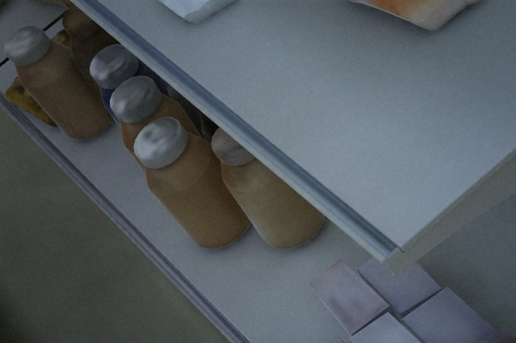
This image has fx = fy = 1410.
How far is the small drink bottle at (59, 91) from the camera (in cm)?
141.0
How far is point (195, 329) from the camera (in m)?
1.30
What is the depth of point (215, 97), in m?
0.80
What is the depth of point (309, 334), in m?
1.12
